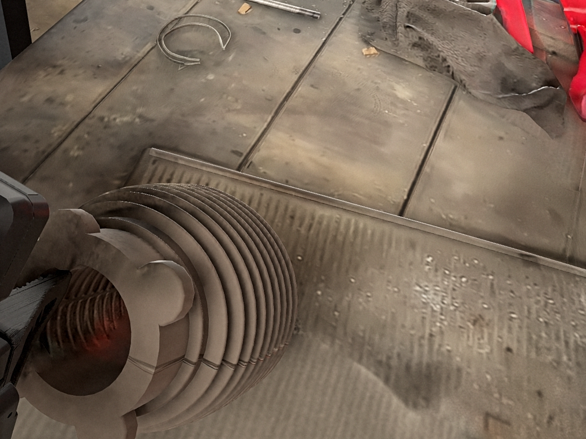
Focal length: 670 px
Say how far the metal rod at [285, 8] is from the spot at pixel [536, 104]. 264 millimeters
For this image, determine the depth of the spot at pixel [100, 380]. 325 millimeters
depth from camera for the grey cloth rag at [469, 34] 672 millimeters
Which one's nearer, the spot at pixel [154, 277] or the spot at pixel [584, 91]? the spot at pixel [154, 277]
